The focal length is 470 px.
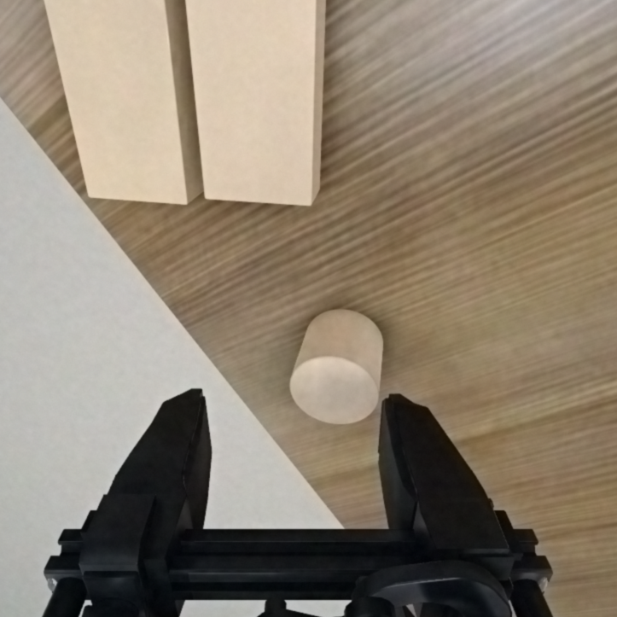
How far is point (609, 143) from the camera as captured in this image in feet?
0.43

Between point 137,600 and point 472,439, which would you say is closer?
point 137,600

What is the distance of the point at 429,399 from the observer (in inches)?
7.30

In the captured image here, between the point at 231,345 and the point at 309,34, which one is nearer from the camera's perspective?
the point at 309,34

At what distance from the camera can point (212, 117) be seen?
0.12 metres

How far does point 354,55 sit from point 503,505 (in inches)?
7.44

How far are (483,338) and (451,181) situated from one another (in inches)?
2.27

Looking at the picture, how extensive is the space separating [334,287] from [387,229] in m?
0.03

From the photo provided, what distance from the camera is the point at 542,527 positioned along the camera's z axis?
0.691ft

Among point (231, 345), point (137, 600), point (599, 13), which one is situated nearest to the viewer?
point (137, 600)

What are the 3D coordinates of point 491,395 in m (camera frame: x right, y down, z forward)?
(0.070, 0.034, 0.179)

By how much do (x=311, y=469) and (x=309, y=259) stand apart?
10.7 cm

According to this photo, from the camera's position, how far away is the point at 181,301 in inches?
7.16

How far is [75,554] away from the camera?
95mm

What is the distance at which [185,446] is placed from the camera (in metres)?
0.11

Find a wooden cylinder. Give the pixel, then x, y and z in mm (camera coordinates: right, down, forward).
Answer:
(346, 392), at (12, 28, 151)

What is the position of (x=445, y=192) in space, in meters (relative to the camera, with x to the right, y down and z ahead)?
(0.041, -0.035, 0.145)

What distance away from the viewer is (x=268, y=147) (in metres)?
0.12
